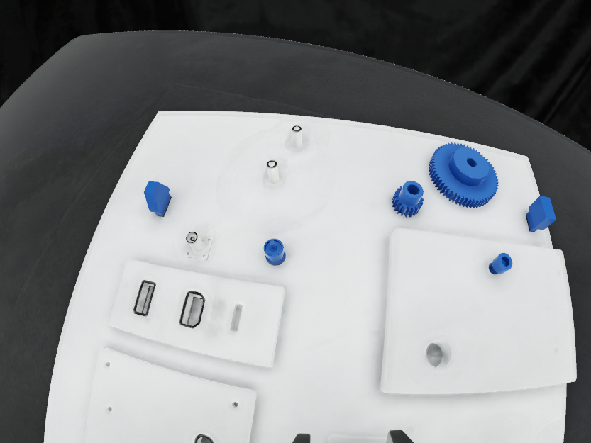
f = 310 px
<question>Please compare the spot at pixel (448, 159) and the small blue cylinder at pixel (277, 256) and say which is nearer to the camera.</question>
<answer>The small blue cylinder at pixel (277, 256)</answer>
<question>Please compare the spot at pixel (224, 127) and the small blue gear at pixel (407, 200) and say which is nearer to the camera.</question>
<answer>The small blue gear at pixel (407, 200)</answer>
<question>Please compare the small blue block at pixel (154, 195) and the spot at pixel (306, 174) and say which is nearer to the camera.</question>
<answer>The small blue block at pixel (154, 195)</answer>
